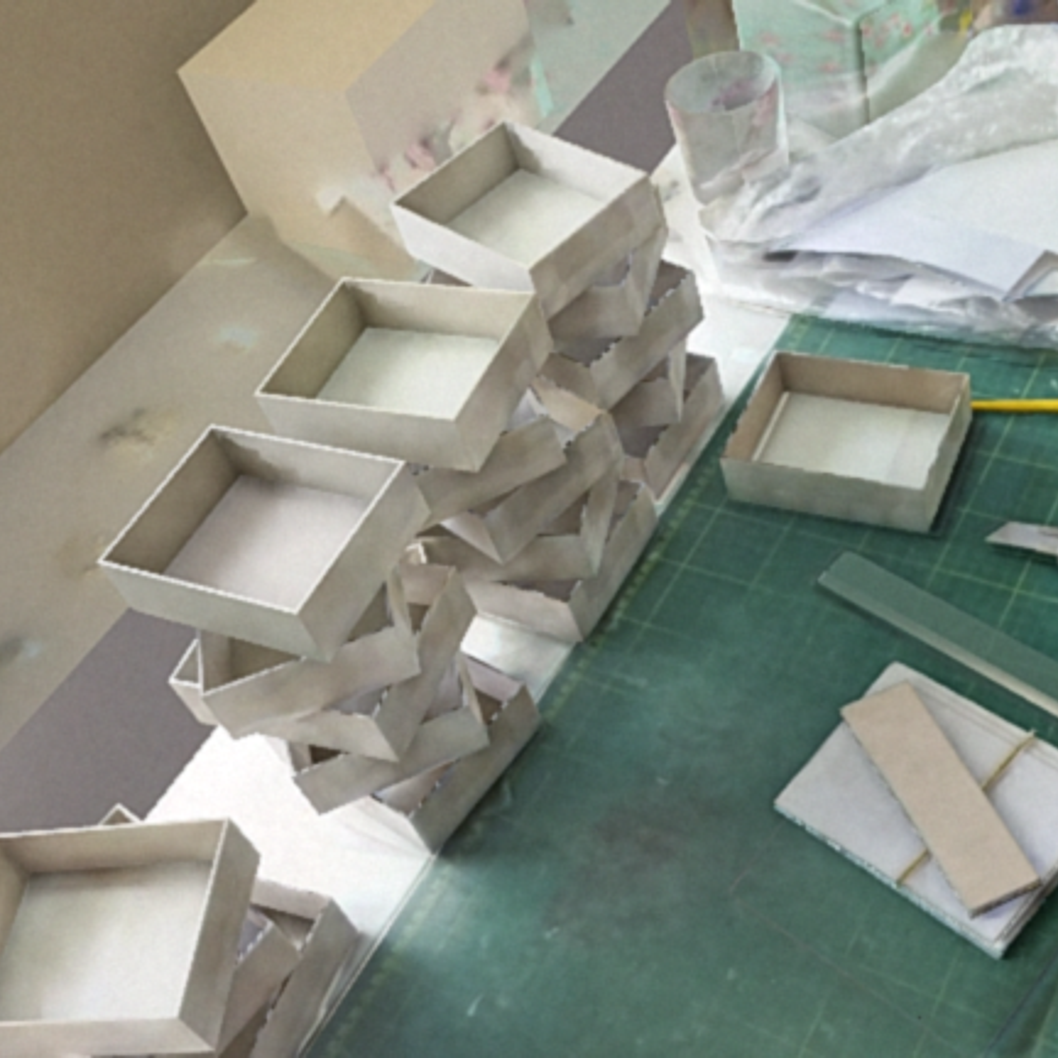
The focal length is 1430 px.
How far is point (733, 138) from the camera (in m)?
1.097
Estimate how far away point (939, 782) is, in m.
0.756
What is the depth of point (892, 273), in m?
1.010
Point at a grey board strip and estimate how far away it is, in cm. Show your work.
Location: (892, 750)
Endpoints: (906, 815), (971, 774)
Size in pixels = √((971 − 906)² + (815 − 774)²) = 77 px
Physical size ≈ 4.2 cm
Depth = focal length × physical size / size in pixels = 1430 × 4.2 / 77 = 78.0 cm
